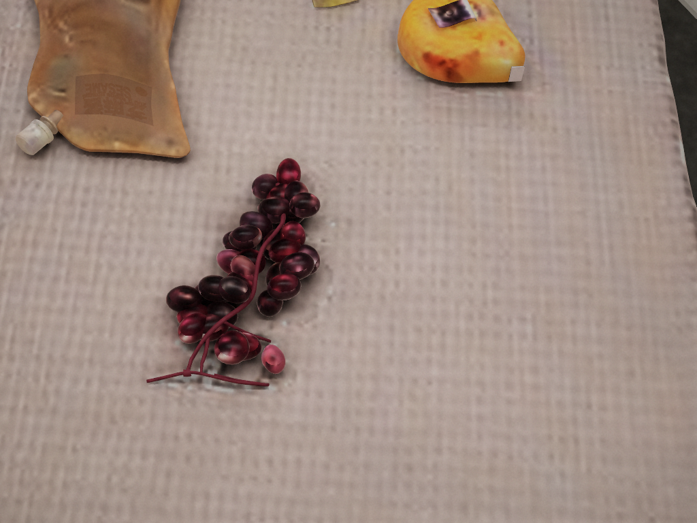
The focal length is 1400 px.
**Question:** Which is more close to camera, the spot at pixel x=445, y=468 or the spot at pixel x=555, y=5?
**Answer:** The closer one is the spot at pixel x=445, y=468.

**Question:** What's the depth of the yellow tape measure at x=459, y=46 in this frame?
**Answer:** Depth: 973 mm.

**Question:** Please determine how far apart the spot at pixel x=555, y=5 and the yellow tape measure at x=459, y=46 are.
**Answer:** Roughly 115 mm in a straight line.

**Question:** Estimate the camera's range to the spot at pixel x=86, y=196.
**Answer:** 925 mm.

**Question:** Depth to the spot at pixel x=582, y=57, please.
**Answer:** That's 1021 mm.

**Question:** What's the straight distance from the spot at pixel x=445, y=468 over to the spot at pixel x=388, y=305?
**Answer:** Approximately 117 mm.

